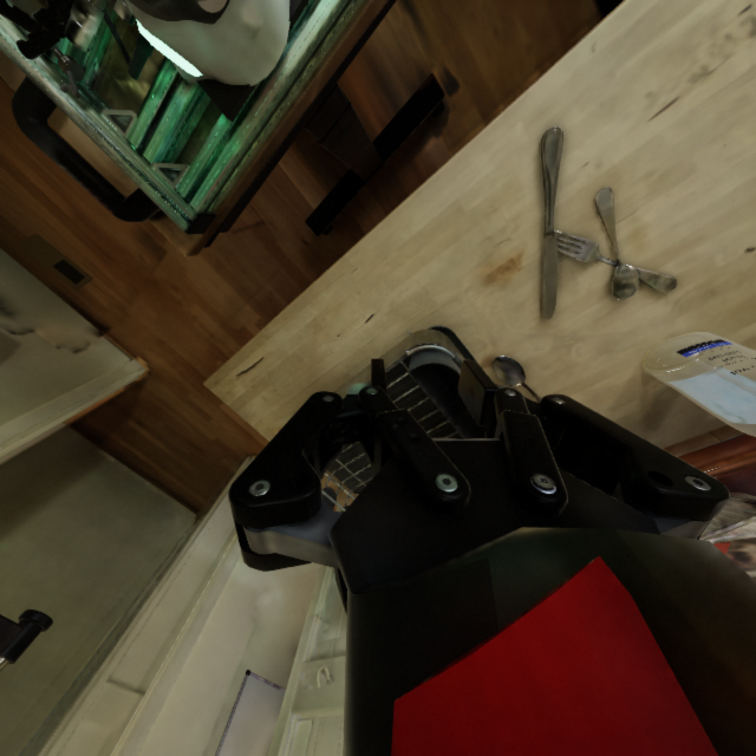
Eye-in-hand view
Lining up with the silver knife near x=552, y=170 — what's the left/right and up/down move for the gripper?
Right by 21.5 cm / up by 15.0 cm.
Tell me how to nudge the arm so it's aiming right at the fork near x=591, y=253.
Right by 29.2 cm / up by 5.2 cm.
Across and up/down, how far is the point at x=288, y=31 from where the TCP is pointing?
Left by 10.9 cm / up by 27.9 cm.
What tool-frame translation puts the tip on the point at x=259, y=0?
Left by 12.6 cm / up by 27.5 cm / forward by 25.5 cm.
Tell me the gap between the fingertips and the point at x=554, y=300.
Approximately 39.1 cm.
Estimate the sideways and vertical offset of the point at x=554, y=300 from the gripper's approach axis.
Right by 26.5 cm / down by 1.6 cm.
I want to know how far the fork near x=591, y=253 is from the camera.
Approximately 40.8 cm.
